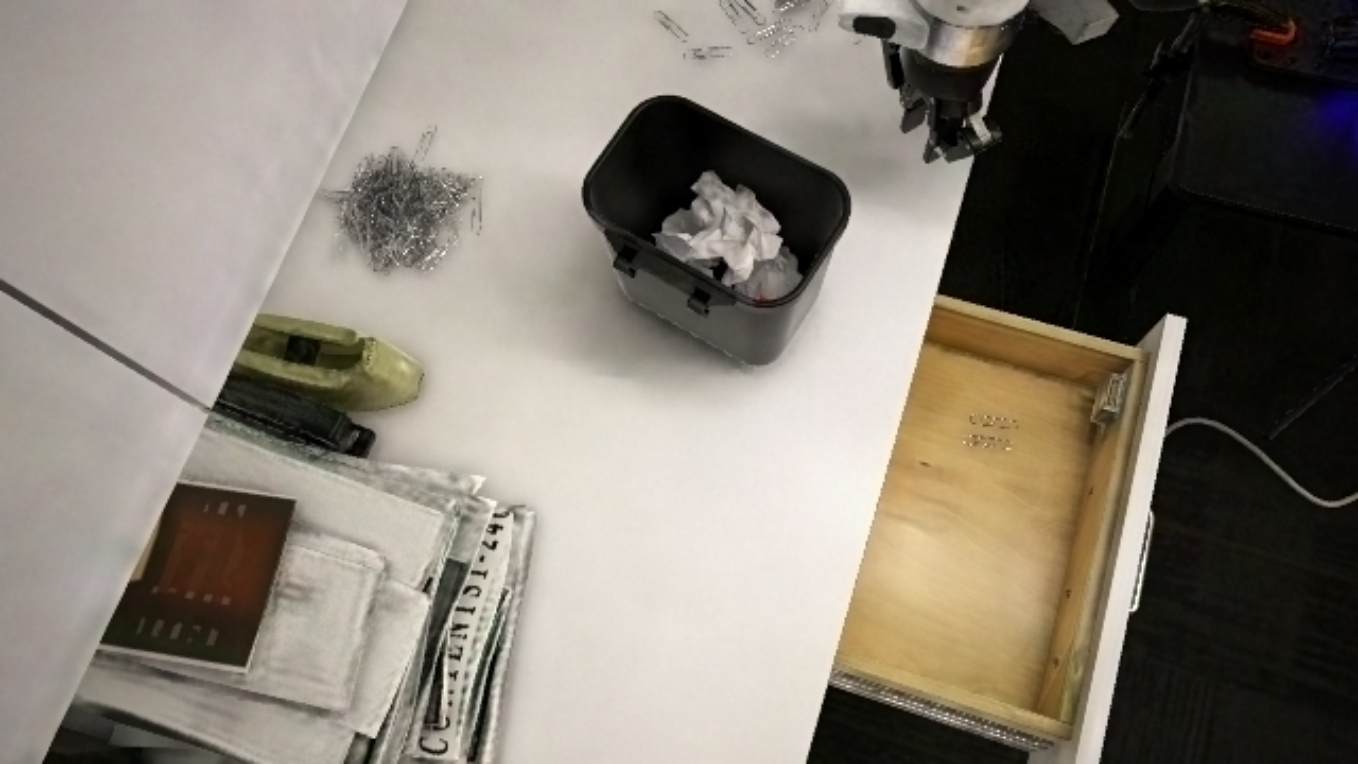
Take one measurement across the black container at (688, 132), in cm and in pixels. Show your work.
Real size: about 19.8 cm
Edge pixels: (592, 167), (821, 284)
Apparent size = sqrt((821 - 592)^2 + (284 - 167)^2) = 257 px
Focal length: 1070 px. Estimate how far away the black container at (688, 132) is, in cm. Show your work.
Depth = focal length * real size / apparent size = 1070 * 19.8 / 257 = 82.4 cm
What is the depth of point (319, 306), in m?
0.975
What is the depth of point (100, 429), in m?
0.391
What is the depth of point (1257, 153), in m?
1.050
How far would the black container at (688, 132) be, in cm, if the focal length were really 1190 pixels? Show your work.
Depth = focal length * real size / apparent size = 1190 * 19.8 / 257 = 91.7 cm
